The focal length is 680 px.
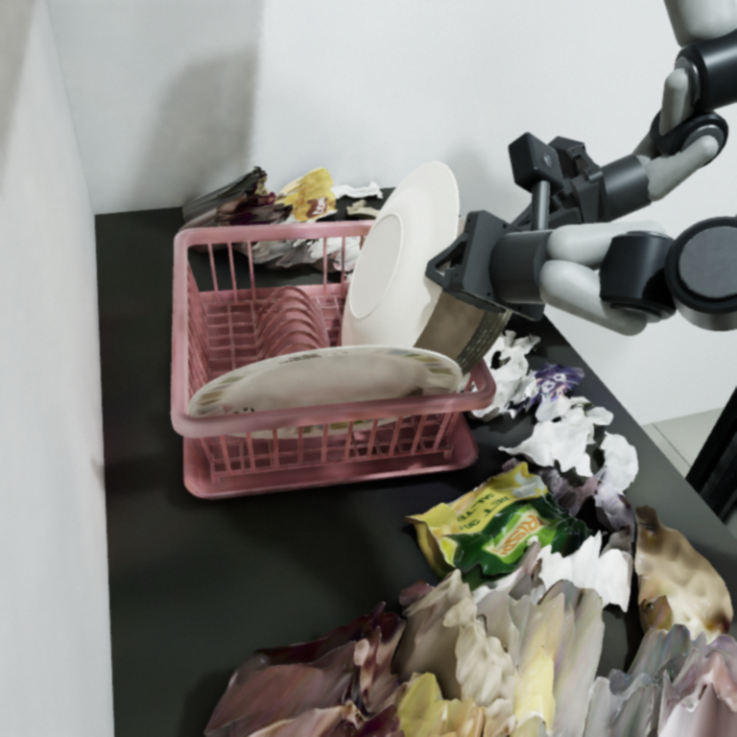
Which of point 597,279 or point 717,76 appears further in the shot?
point 717,76

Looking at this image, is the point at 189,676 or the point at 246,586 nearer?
the point at 189,676

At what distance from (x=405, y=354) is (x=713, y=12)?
0.416 m

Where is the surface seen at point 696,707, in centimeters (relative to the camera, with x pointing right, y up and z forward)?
(22.5, -23.3, 46.4)

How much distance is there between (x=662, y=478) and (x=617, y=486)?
0.070 m

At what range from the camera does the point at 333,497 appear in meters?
0.692

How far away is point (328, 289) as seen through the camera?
37.13 inches

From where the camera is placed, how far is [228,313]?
2.910 feet

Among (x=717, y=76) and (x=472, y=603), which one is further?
(x=717, y=76)

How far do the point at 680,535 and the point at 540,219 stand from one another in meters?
0.322

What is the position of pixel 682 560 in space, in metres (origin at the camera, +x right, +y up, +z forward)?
(0.281, -0.172, 0.603)

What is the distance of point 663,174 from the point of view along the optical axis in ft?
2.178

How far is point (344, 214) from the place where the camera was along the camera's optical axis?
115.5 centimetres

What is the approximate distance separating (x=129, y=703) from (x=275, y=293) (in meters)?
0.487

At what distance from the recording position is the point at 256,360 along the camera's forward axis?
84.6 centimetres

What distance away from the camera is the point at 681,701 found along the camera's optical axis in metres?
0.463

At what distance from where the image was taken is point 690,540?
2.230 feet
